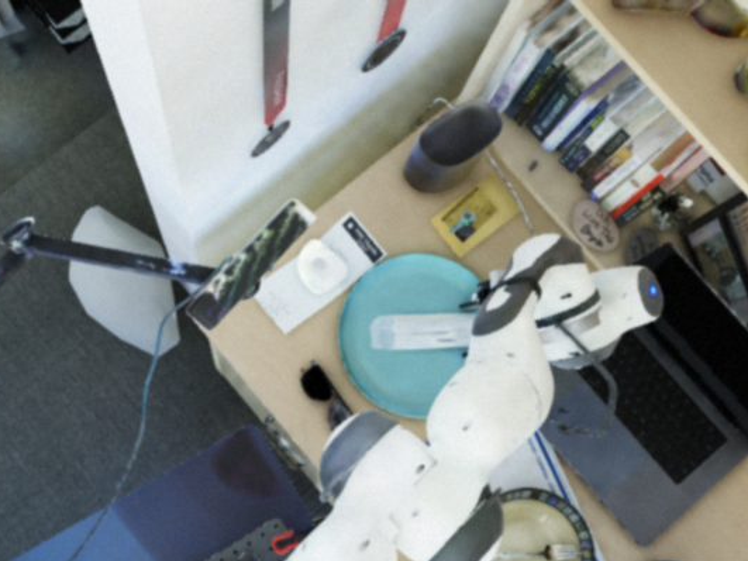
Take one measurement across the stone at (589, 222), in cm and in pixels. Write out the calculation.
Actual span ≈ 8.9 cm
Endpoints: (574, 207), (614, 246)
Span in the image = √((614 − 574)² + (246 − 207)²) = 56 px
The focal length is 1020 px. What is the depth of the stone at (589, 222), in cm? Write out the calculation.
Depth = focal length × actual span / span in the image = 1020 × 8.9 / 56 = 162.1 cm
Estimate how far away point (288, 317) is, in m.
1.655
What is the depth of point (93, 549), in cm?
162.2
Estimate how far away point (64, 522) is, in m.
2.345
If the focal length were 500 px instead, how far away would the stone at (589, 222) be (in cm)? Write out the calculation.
Depth = focal length × actual span / span in the image = 500 × 8.9 / 56 = 79.5 cm
